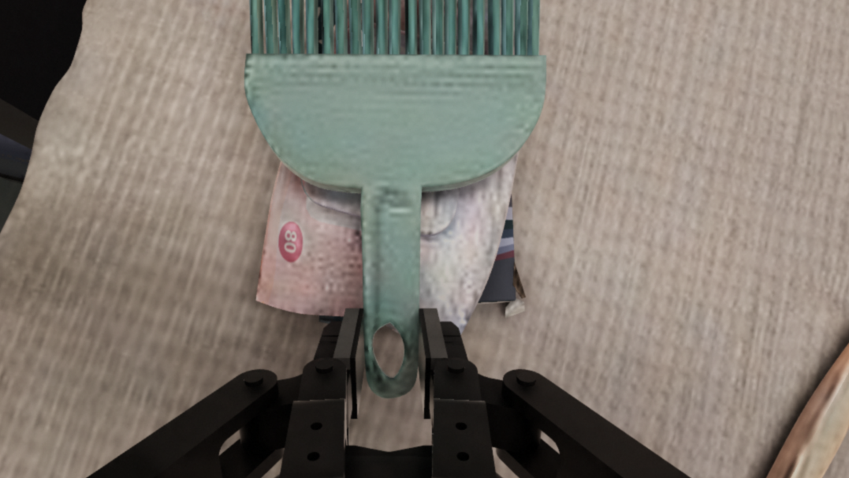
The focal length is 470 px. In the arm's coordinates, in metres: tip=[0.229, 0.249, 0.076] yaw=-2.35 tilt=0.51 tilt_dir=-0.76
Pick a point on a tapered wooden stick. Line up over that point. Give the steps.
Tapered wooden stick: pixel (805, 475)
Spot straight below the gripper: (394, 338)
Gap right in the picture ≈ 0.181 m
Gap up in the picture ≈ -0.061 m
Picture right, in the arm's axes = (cos(yaw), sin(yaw)) = (cos(-2.35), sin(-2.35)) = (-0.703, -0.711)
Picture up, in the arm's axes = (-sin(yaw), cos(yaw)) = (0.711, -0.703)
Move = gap right * picture right + gap up * picture up = 0.181 * (-0.703, -0.711) + (-0.061) * (0.711, -0.703) = (-0.171, -0.086) m
Target = tip + move = (0.229, 0.249) + (-0.171, -0.086) = (0.058, 0.163) m
Length of the move = sqrt((-0.171)^2 + (-0.086)^2) = 0.191 m
Lined up before moving (within 0.02 m)? 0.191 >= 0.02, so no
